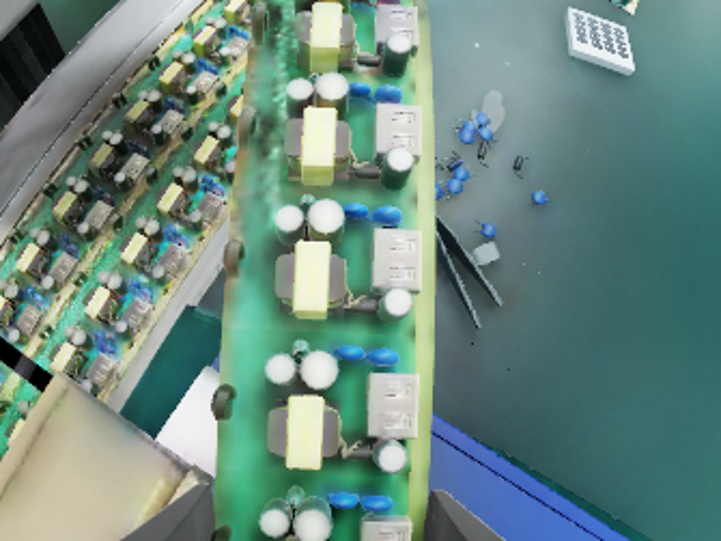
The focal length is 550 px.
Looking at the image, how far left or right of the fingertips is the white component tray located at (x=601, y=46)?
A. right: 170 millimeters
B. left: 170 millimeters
A

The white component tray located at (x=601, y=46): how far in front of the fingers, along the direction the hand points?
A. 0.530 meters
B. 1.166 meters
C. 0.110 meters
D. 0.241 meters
D

